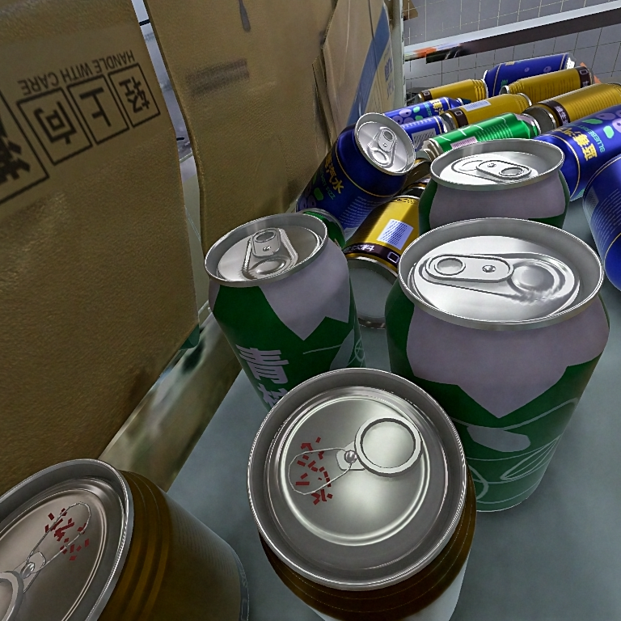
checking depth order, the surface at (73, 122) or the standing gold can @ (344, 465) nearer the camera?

Weighing the surface at (73, 122) against the standing gold can @ (344, 465) for camera distance, the nearer is the standing gold can @ (344, 465).

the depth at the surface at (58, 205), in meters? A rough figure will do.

Relative to the camera, the surface at (58, 205) sits at a depth of 0.13 m.

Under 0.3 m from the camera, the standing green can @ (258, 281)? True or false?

True

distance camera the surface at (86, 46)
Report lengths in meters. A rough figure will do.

The surface at (86, 46) has a depth from the camera of 0.13 m.

